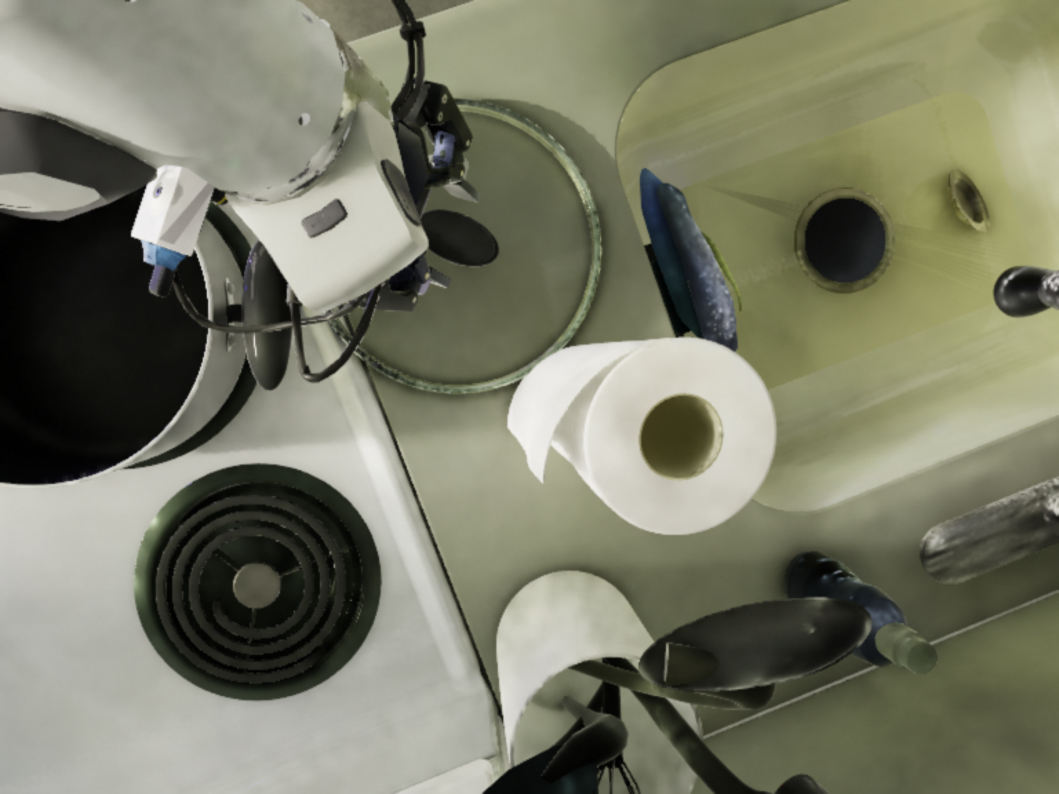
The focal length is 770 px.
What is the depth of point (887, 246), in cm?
84.1
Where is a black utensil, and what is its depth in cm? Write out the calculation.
Location: (771, 633)
Edges: (710, 614), (742, 709)
Size in the image = sqrt((742 - 710)^2 + (709 - 614)^2) = 100 px
Real size ≈ 5.4 cm
Depth = focal length * real size / size in the image = 770 * 5.4 / 100 = 41.6 cm
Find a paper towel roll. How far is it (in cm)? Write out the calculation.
Location: (644, 412)
Edges: (641, 340), (641, 527)
Size in the image = 527 - 340 = 187 px
Real size ≈ 8.5 cm
Depth = focal length * real size / size in the image = 770 * 8.5 / 187 = 35.0 cm
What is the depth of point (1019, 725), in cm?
53.9
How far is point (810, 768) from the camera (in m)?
0.57
